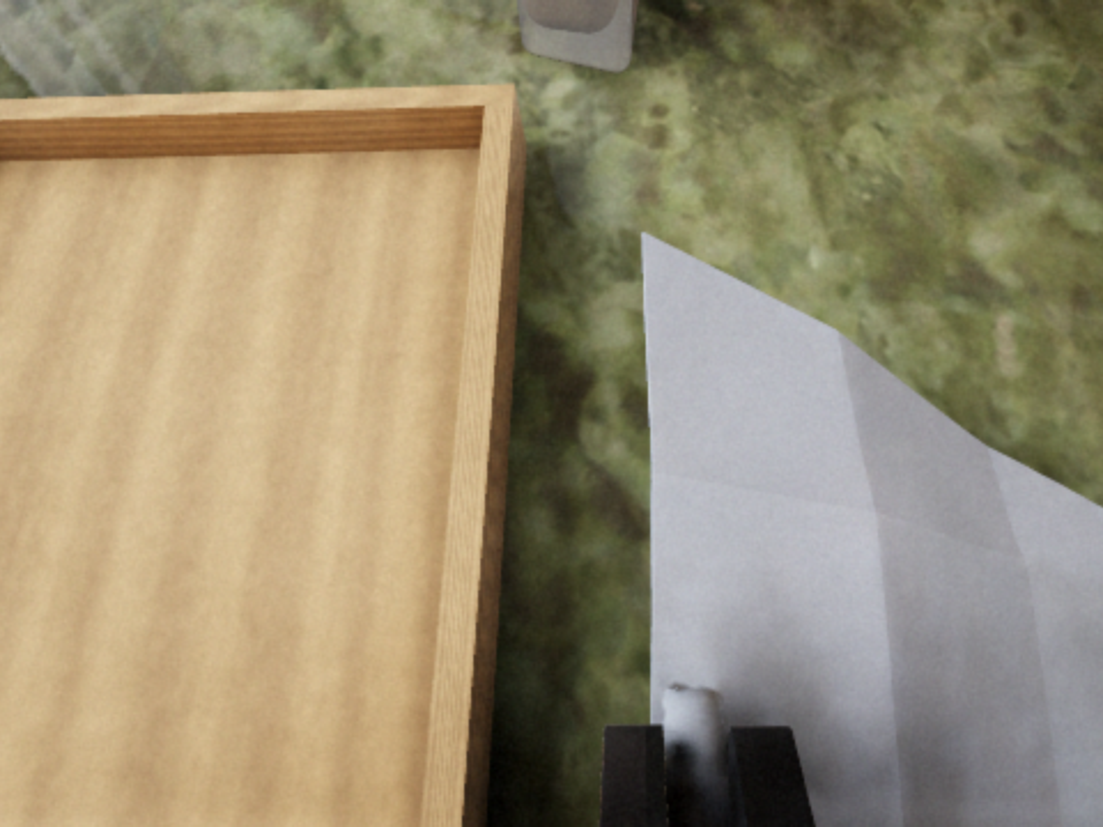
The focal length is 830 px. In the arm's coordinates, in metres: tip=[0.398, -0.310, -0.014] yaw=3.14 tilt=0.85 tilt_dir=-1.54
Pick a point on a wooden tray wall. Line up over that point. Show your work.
Wooden tray wall: pixel (481, 348)
Spot straight below the gripper: (679, 787)
Gap right in the image ~ -0.046 m
Gap up in the image ~ 0.098 m
Image right, in the arm's axes = (cos(yaw), sin(yaw)) = (cos(3.14), sin(3.14)) = (-1.000, 0.002)
Image up, in the arm's axes = (-sin(yaw), cos(yaw)) = (-0.002, -1.000)
Move = gap right * image right + gap up * image up = -0.046 * (-1.000, 0.002) + 0.098 * (-0.002, -1.000) = (0.046, -0.098) m
New position = tip + move = (0.398, -0.310) + (0.046, -0.098) = (0.444, -0.408) m
Distance to move = sqrt(0.046**2 + (-0.098)**2) = 0.108 m
Lined up before moving (within 0.02 m)? 0.108 >= 0.02, so no
